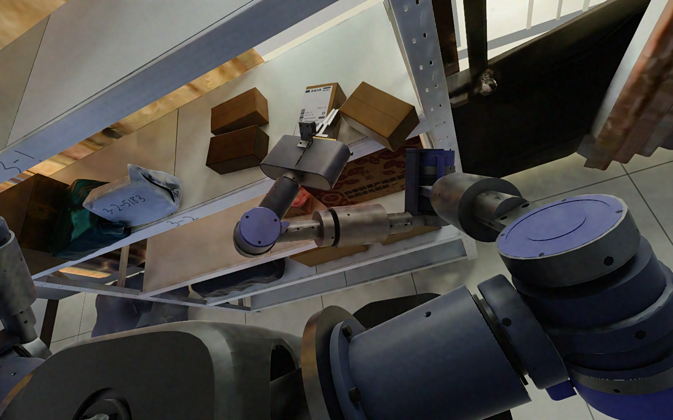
What's the distance from my viewpoint to point column 203, row 226? Report lengths in centimeters. Answer in JSON.
Answer: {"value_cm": 152.3}
Range to the brown box located at column 220, row 153? Report lengths in centimeters. Answer in JSON.
Answer: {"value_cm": 83.4}
The white bagged parcel located at column 128, row 202 to the brown box located at column 220, row 153, how far? Report lengths in centimeters. Answer in JSON.
Answer: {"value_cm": 27.4}
Camera-to-dark green bagged parcel located at column 78, row 230 range? Report lengths in centimeters. Answer in JSON.
Answer: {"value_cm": 90.4}
